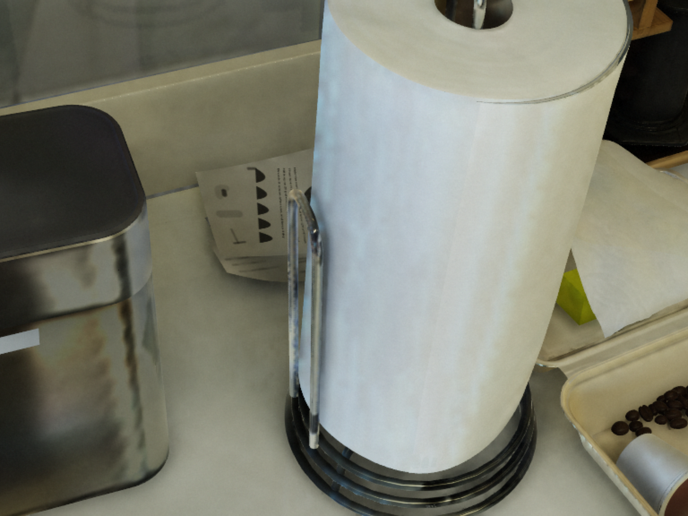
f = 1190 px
lens-to-spot at (528, 165) distance: 54 centimeters.
the white paper @ (666, 276) distance to camera: 82 centimeters.
est. distance the white paper @ (666, 276) to the paper towel holder @ (298, 405): 27 centimeters.
